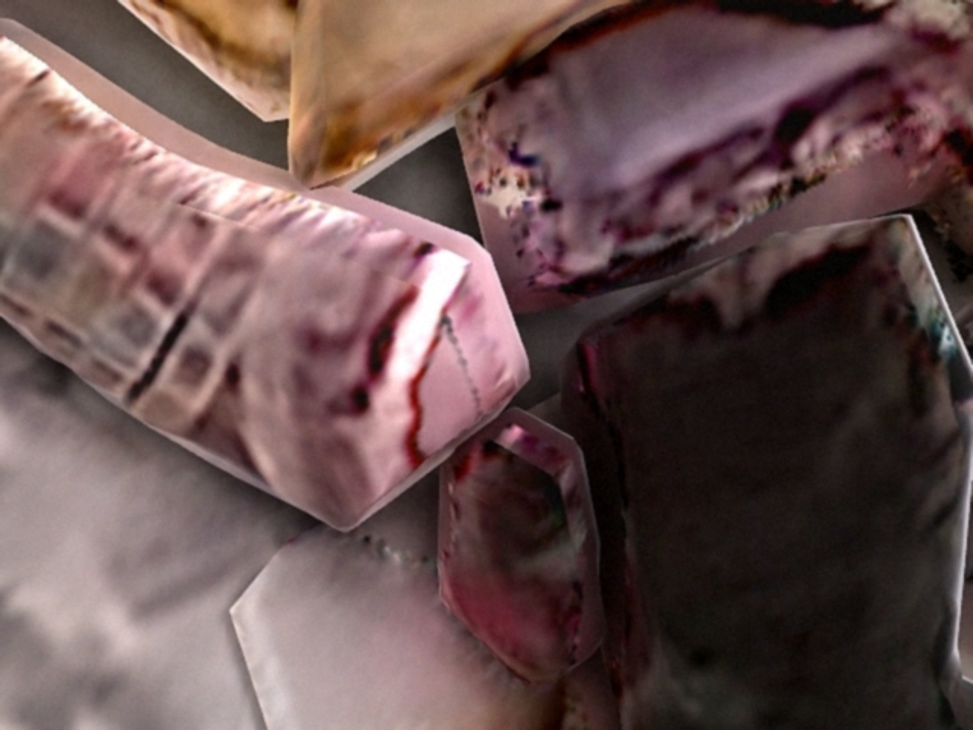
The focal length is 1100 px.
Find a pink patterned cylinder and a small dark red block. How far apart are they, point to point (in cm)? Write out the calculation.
Pink patterned cylinder: pixel (411, 358), depth: about 19.9 cm
Small dark red block: pixel (526, 516), depth: about 20.5 cm
Offset in the image plane: about 3.6 cm
Depth offset = 20.5 - 19.9 = 0.6 cm
Straight-line distance = sqrt(offset in the image plane^2 + depth offset^2) = sqrt(3.6^2 + 0.6^2) = 3.6 cm
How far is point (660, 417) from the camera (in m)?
0.215
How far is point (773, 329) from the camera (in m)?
0.222
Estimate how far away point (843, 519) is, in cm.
21.4
